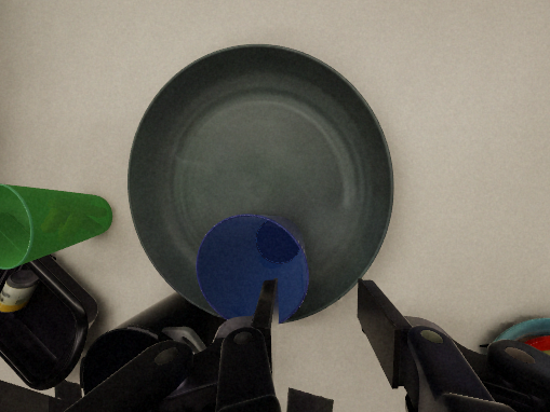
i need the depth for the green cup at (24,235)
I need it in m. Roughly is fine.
It's about 0.25 m away.
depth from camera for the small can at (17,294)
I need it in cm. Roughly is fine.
Roughly 30 cm.
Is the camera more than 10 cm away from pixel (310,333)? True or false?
true
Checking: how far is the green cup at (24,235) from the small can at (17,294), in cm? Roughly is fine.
My estimate is 12 cm.
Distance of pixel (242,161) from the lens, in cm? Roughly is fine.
22 cm, roughly.
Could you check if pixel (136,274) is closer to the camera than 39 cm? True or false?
true
